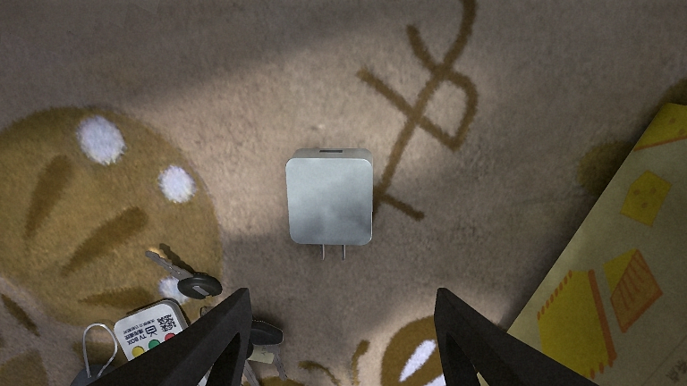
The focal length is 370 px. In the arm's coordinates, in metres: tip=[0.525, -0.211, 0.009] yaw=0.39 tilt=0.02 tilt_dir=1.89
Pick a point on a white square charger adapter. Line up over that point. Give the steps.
White square charger adapter: pixel (327, 196)
Going straight down, the gripper lands at: (343, 204)
Error right in the image ≈ -0.008 m
Error up in the image ≈ 0.004 m
Image right, in the arm's axes = (cos(yaw), sin(yaw)) = (cos(0.39), sin(0.39)) = (0.925, 0.380)
Image up, in the arm's axes = (-sin(yaw), cos(yaw)) = (-0.380, 0.925)
Move = error right × image right + error up × image up = -0.008 × (0.925, 0.380) + 0.004 × (-0.380, 0.925) = (-0.009, 0.001) m
Goal = tip + move = (0.525, -0.211) + (-0.009, 0.001) = (0.516, -0.210) m
Distance to move = √((-0.009)² + 0.001²) = 0.009 m
Already lined up (within 0.02 m)? 0.009 < 0.02, so yes
